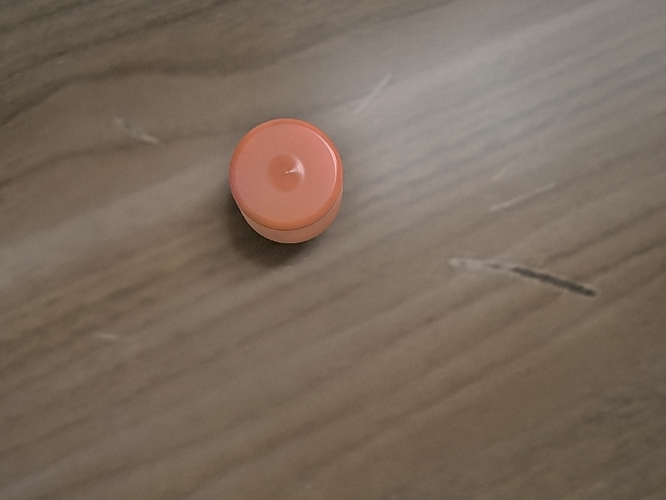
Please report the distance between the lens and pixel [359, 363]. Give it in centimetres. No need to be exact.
around 21 cm
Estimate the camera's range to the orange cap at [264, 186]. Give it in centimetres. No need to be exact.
around 19 cm
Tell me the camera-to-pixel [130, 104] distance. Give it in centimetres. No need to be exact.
around 22 cm
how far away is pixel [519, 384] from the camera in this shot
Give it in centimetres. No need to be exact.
around 21 cm
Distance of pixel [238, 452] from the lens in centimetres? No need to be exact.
around 21 cm
